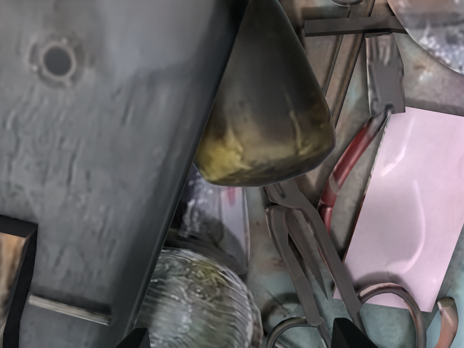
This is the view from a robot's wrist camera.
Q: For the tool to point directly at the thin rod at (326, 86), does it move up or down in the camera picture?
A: To line up on the thin rod at (326, 86), the camera view shows the gripper should go up.
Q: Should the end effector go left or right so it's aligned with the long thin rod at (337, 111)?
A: The lateral correction needed for the long thin rod at (337, 111) is to the right.
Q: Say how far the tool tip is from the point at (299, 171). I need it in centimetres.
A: The point at (299, 171) lies roughly 9.9 cm from the fingertips.
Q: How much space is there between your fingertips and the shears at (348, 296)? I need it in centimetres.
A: From the fingertips, the distance to the shears comes to 15.8 cm.
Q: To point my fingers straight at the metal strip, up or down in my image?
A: The gripper, to aim squarely at the metal strip, must move in the image up.
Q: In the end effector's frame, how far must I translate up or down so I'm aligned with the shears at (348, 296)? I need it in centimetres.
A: For the arm to point straight at the shears at (348, 296), its up/down shift in the gripper's frame is 8.5 cm down.
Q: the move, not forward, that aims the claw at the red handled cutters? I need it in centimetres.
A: The sideways and vertical offset from the gripper's axis to the red handled cutters is 6.9 cm right and 2.2 cm up.
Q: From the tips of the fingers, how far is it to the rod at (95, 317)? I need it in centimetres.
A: Measured at the fingertips, my distance to the rod at (95, 317) is 7.5 cm.
